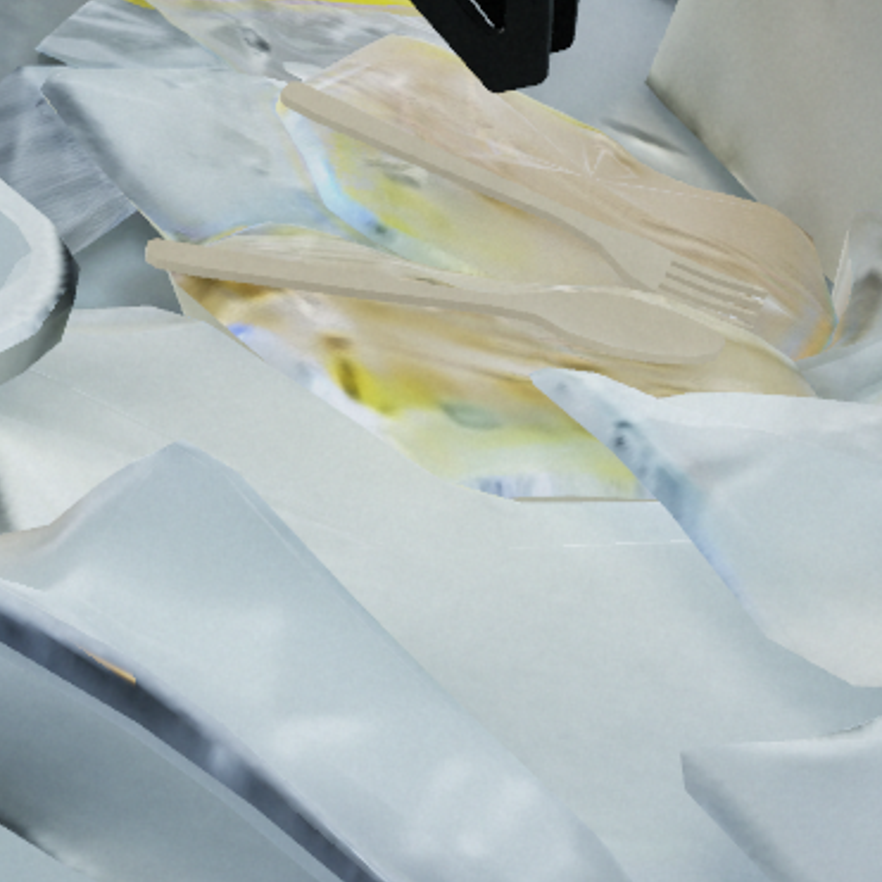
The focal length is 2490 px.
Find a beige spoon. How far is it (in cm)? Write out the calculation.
Position in the image: (647, 326)
Opposite edges: (172, 240), (724, 346)
Span in pixels = sqrt((724 - 172)^2 + (346 - 240)^2) = 562 px
Actual span ≈ 12.5 cm
Distance from the camera = focal length * actual span / span in pixels = 2490 * 12.5 / 562 = 55.4 cm
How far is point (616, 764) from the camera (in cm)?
38.7
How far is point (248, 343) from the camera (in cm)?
51.8
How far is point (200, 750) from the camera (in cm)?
33.3
